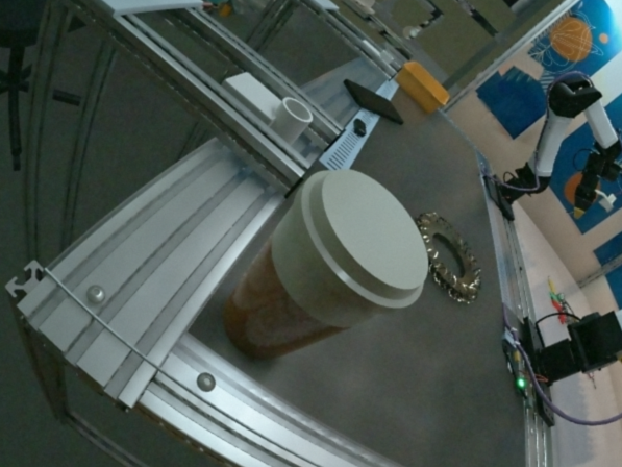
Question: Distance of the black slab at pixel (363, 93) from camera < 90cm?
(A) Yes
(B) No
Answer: A

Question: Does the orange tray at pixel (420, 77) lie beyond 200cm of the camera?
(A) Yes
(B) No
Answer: B

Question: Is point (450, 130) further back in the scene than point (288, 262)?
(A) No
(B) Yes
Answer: B

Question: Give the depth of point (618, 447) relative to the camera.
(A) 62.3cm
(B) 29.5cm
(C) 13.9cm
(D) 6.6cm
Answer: A

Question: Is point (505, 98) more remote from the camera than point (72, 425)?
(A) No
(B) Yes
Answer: B

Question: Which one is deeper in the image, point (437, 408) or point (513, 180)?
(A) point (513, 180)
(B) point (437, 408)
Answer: A

